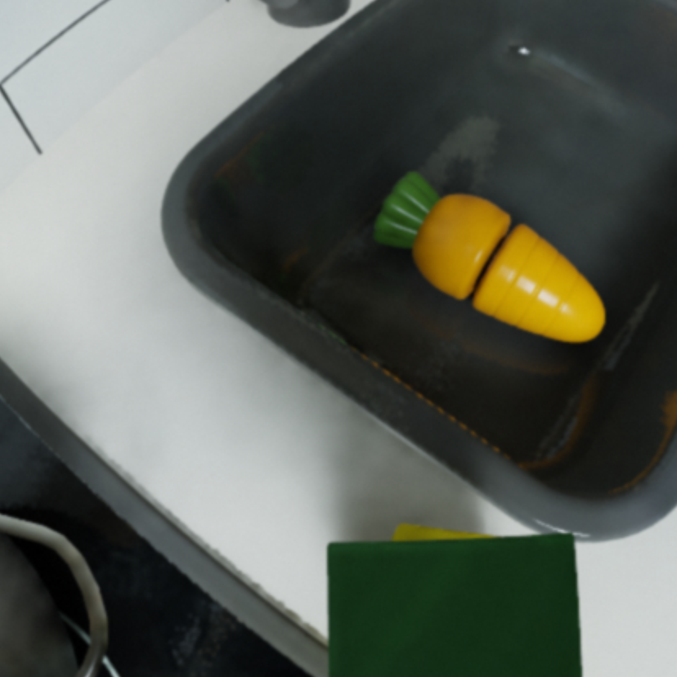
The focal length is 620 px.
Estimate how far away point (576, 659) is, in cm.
5.6
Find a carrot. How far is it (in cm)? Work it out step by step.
Pixel: (471, 231)
Edge pixels: (389, 196), (598, 332)
Span in pixels = √((598 - 389)² + (332 - 196)²) = 249 px
Physical span ≈ 8.9 cm
Depth = focal length × physical span / span in pixels = 620 × 8.9 / 249 = 22.2 cm
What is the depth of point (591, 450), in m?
0.20
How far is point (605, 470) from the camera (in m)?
0.18
